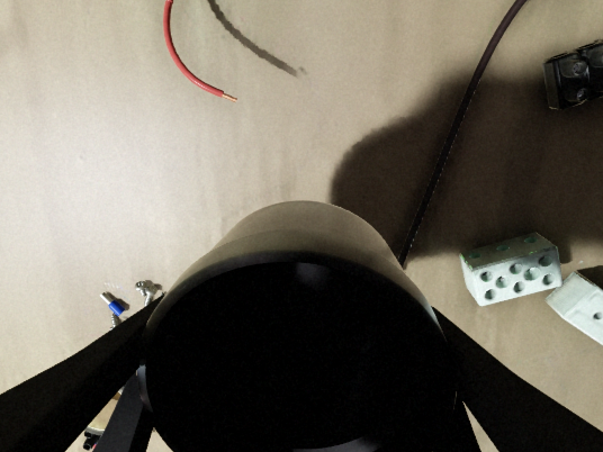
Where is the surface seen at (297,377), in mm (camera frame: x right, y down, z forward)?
(-1, 53, 136)

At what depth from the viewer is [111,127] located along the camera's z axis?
0.176 metres

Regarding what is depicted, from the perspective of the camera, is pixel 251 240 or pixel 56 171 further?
pixel 56 171

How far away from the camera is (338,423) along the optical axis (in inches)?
4.54

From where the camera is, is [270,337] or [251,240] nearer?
[251,240]

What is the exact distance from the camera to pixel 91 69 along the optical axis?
0.167 m

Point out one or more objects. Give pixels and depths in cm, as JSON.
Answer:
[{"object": "white block", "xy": [511, 268], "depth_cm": 17.8}, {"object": "black terminal block", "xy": [597, 78], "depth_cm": 14.9}, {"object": "black cylindrical container", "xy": [304, 365], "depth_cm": 13.9}, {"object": "dark wire", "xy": [430, 187], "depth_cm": 17.4}]

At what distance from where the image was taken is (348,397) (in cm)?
12.2

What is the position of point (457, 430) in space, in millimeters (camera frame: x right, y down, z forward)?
(36, 48, 92)

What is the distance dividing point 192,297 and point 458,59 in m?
0.144

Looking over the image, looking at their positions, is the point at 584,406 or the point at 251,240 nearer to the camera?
the point at 251,240

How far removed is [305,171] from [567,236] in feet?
0.427

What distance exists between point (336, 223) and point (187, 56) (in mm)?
114

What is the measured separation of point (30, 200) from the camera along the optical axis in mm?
191

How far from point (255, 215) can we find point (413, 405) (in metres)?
0.066

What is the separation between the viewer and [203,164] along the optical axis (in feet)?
0.593

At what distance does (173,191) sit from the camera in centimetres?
18.6

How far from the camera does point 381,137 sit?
17.2cm
